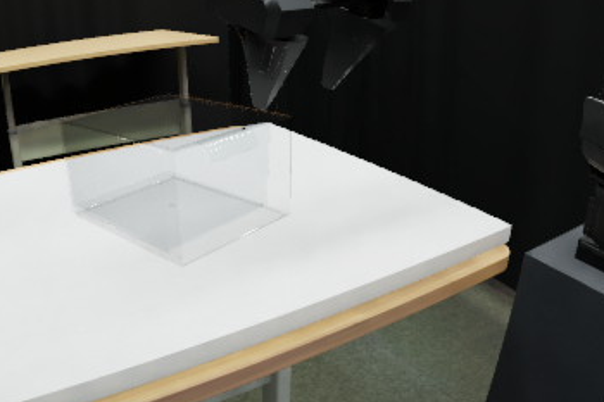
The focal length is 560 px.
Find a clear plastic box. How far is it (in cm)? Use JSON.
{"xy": [157, 176], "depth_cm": 47.6}
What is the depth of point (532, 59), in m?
1.34
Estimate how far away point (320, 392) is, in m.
1.33
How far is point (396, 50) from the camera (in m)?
1.87
